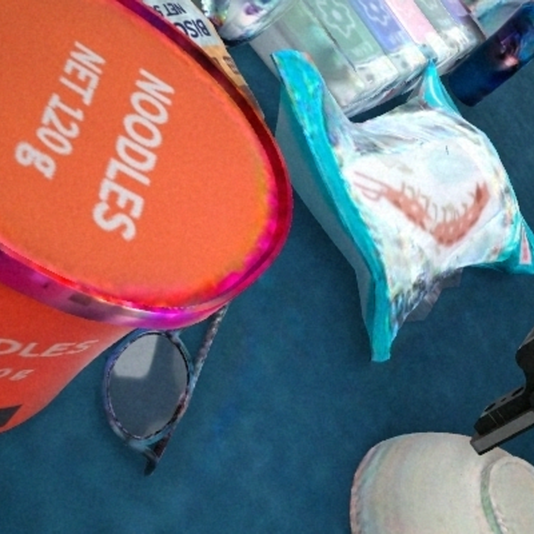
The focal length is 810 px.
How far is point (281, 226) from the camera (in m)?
0.250
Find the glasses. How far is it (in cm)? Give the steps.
Location: (142, 410)
Edges: (109, 355), (193, 389)
Size in pixels = √((193 − 109)² + (389 − 355)²) = 91 px
Actual size ≈ 3.8 cm
Depth = focal length × actual size ÷ size in pixels = 810 × 3.8 ÷ 91 = 33.8 cm
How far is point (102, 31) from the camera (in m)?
0.243
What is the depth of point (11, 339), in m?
0.215
